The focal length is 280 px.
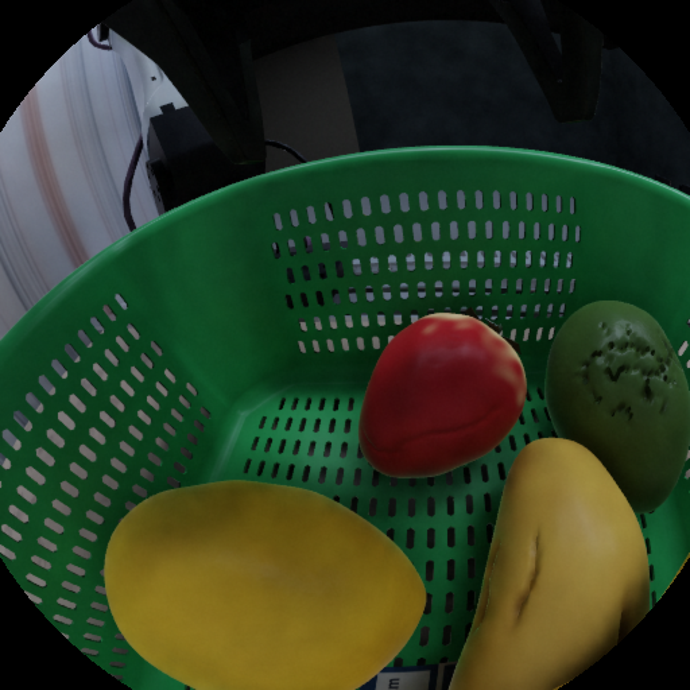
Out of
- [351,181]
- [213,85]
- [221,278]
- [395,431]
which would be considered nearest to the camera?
[213,85]

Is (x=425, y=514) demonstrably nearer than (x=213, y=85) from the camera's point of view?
No

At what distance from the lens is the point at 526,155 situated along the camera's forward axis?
0.075 meters

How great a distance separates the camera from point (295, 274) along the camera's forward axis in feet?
0.386

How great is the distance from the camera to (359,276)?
11.4 centimetres

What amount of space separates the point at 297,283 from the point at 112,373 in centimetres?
8.5

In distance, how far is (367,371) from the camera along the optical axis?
0.136 meters

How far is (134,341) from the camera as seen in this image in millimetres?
86

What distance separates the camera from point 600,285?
0.089m

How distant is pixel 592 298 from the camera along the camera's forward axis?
94mm

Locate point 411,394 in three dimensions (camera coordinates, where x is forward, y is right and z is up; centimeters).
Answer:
(7.2, 1.8, -1.3)

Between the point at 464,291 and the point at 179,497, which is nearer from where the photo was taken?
the point at 179,497

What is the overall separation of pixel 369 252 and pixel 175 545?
111mm

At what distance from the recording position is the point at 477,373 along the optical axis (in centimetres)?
6.8

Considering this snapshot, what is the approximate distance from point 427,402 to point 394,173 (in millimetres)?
82

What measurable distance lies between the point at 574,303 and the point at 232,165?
217mm

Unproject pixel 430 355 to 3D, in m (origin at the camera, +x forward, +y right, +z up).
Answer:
(0.075, 0.024, -0.003)
